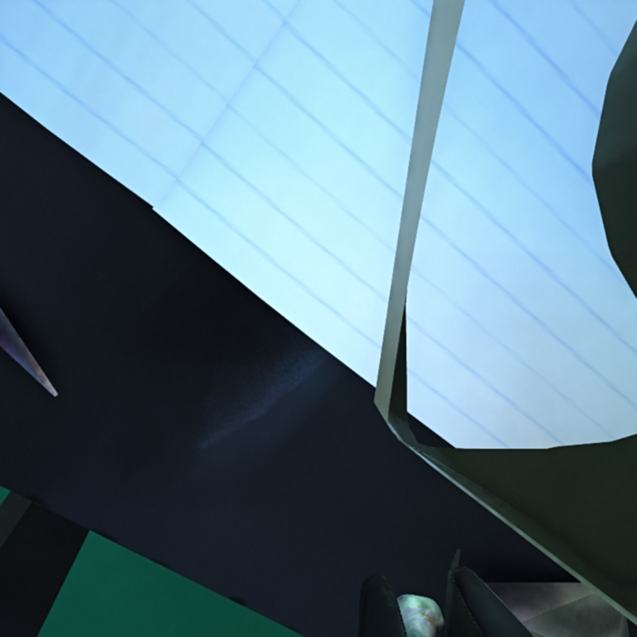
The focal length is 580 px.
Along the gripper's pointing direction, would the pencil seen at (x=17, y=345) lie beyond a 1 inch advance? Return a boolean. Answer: True
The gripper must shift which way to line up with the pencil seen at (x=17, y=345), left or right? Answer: Left
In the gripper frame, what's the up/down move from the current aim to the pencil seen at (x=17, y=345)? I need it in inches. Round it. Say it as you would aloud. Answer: Up one inch
